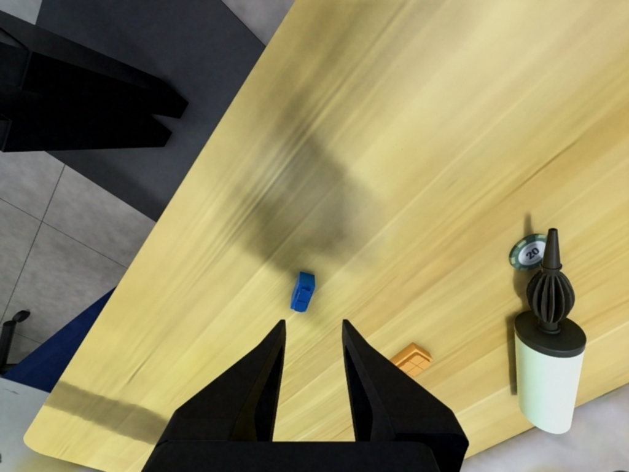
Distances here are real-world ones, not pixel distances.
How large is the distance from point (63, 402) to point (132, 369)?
127 millimetres

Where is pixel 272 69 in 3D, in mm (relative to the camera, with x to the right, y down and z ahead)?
(-29, -114, 146)

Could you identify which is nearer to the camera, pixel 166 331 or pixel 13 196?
pixel 166 331

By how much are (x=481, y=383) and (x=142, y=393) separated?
0.46m

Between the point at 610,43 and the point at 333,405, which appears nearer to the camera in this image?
the point at 610,43

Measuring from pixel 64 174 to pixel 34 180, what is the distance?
0.421 ft

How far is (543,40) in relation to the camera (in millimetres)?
144

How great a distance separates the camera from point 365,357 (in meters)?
0.09

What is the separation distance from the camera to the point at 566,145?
0.17 meters

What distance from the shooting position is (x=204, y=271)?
208 millimetres

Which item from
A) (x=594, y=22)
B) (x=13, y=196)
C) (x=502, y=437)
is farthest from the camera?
(x=13, y=196)

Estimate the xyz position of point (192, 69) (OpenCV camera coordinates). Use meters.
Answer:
(-0.307, -0.420, 0.538)

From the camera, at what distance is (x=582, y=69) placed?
0.495 ft

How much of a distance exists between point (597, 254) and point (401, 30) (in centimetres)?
28.2

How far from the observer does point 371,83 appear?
0.15 meters

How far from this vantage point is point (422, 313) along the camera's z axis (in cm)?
23.8

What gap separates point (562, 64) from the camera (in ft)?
0.49

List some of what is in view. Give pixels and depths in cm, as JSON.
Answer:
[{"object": "blue brick", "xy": [304, 296], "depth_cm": 19.5}]
